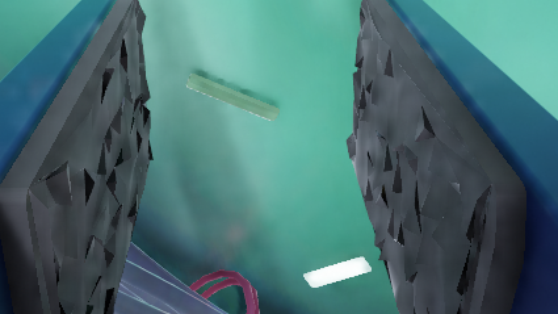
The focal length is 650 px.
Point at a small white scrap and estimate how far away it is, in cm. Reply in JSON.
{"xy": [344, 272], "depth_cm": 13.8}
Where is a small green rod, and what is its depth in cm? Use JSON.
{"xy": [231, 100], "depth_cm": 11.9}
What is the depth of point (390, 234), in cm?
6.8
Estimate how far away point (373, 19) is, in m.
0.078
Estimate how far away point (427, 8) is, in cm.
7.5
